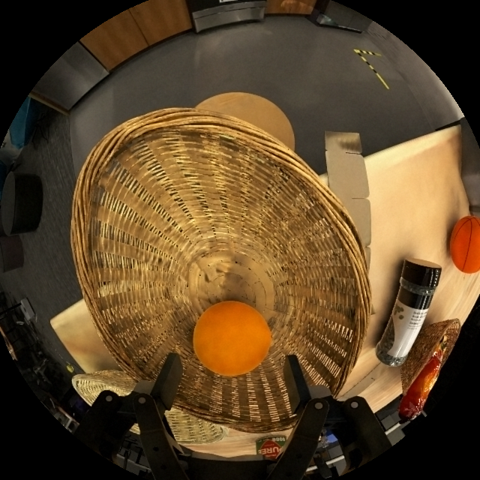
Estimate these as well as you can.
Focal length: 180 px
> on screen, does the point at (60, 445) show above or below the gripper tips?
Below.
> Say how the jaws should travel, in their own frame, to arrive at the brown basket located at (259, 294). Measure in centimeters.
2.1 cm to the right, 3.4 cm up and 3.6 cm forward.
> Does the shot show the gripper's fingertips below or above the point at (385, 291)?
Below.
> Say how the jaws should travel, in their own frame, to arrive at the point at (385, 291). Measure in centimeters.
16.8 cm to the right, 1.8 cm up and 4.2 cm forward.
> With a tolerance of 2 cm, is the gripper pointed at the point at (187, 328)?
No.
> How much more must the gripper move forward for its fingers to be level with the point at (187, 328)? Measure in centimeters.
3.3 cm.
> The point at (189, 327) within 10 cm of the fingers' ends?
Yes.
